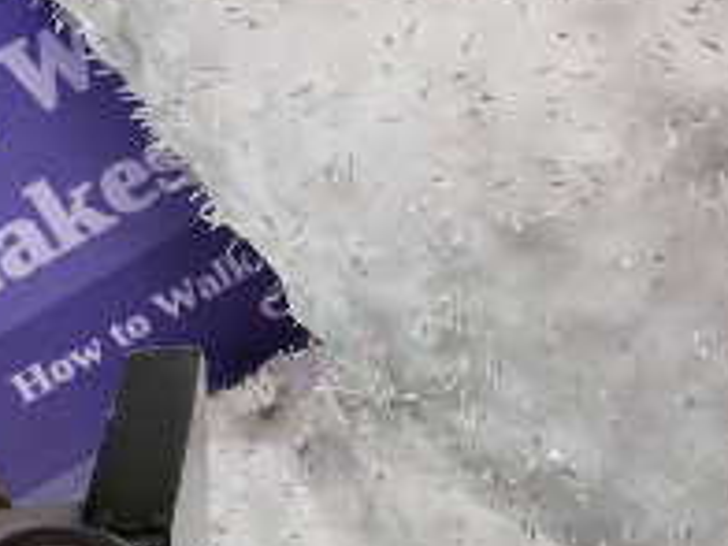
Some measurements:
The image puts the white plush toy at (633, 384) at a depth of 0.170 metres.
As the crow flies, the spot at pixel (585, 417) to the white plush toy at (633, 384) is 0.007 metres.
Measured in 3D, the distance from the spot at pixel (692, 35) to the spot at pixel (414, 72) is 0.028 metres.
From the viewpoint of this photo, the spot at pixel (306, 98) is 0.168 metres away.
